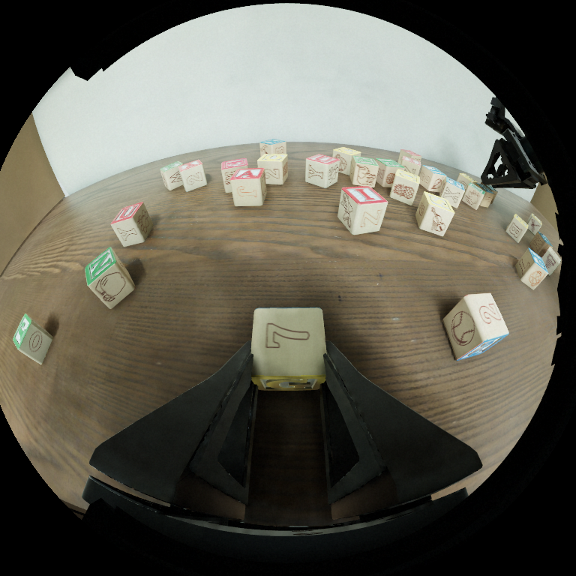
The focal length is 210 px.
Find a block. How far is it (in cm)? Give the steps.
Location: (301, 334)
Edges: (251, 349), (326, 349)
Size in pixels = 326 - 251 = 75 px
Physical size ≈ 2.9 cm
Depth = focal length · physical size / size in pixels = 210 · 2.9 / 75 = 8.1 cm
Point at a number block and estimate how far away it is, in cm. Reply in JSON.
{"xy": [466, 322], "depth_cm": 9.2}
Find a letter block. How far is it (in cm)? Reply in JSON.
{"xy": [528, 272], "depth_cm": 12.7}
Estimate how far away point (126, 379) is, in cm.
9.6
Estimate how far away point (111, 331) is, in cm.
11.6
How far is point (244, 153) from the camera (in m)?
0.324
